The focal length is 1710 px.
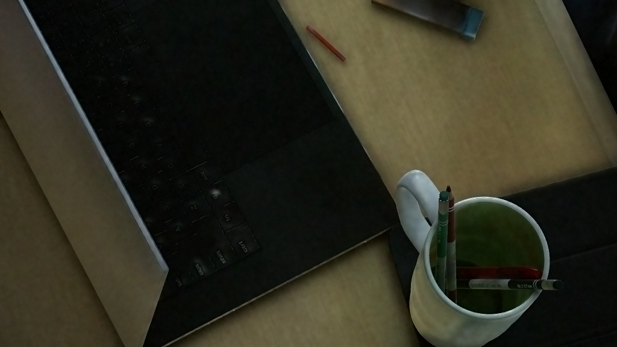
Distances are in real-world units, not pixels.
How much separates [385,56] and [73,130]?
33.1 cm

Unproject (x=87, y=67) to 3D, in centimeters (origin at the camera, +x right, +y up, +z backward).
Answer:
(-17.2, 8.2, -133.2)

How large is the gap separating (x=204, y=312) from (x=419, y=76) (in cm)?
25.9

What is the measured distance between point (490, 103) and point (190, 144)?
241 mm

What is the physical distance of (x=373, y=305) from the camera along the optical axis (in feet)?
4.28

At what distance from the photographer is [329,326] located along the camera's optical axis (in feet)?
4.26

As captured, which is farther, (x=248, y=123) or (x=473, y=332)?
(x=248, y=123)

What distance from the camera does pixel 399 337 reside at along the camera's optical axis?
1299 mm

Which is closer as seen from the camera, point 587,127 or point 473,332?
point 473,332

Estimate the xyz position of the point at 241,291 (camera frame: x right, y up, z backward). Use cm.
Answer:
(-5.0, -8.8, -128.7)

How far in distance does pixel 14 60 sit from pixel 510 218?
1.189ft

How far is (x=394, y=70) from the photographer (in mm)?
1363

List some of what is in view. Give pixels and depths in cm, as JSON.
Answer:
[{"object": "small red rod", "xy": [341, 58], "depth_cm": 136.0}, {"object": "writing utensil", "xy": [551, 286], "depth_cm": 111.8}, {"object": "green pencil", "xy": [441, 261], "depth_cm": 118.5}]

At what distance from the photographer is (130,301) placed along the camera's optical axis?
46.72 inches

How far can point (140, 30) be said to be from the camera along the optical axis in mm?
1344

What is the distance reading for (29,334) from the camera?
50.57 inches

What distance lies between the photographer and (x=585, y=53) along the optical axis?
4.534ft
